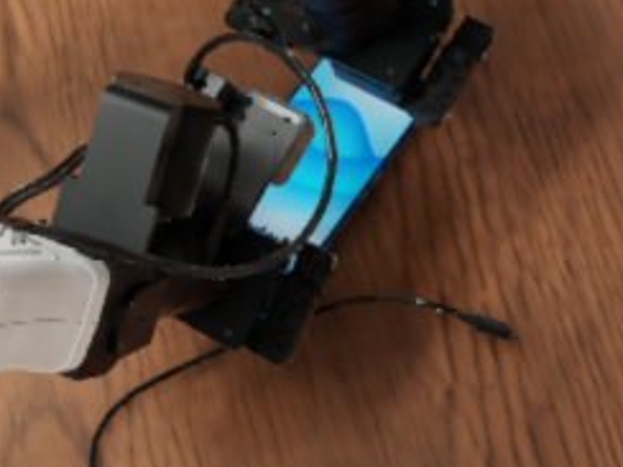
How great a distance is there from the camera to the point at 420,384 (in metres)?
1.199

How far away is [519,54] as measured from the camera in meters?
1.327

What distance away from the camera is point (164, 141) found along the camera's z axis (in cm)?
101.2

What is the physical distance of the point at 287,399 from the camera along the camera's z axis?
1194 millimetres

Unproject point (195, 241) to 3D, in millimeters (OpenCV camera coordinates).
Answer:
(-60, 4, 1096)

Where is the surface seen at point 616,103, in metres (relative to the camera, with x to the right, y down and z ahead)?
(0.189, -0.081, 1.306)

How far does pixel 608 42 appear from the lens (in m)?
1.332

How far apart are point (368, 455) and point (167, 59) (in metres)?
0.304

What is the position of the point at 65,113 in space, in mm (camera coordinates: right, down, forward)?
(-153, -74, 1303)

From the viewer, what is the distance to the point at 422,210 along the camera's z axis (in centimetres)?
126.3

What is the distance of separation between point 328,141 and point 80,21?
1.202 feet

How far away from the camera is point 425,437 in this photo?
118.1 centimetres

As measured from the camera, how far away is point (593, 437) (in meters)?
1.181

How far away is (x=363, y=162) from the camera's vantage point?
4.173 feet
